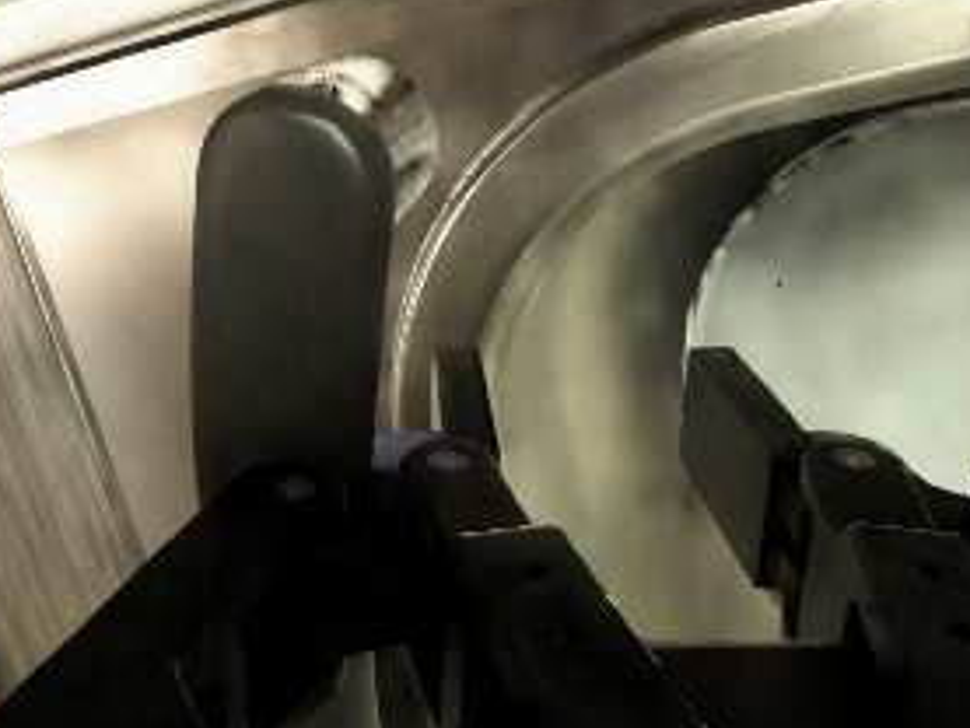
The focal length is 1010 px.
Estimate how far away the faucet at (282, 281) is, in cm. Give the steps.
Actual size: about 2.3 cm
Edge pixels: (192, 278), (387, 285)
Apparent size = sqrt((387 - 192)^2 + (285 - 278)^2) = 195 px
Depth = focal length * actual size / apparent size = 1010 * 2.3 / 195 = 11.9 cm
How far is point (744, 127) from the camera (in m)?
0.23
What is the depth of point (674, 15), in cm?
22.8
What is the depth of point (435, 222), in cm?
25.7
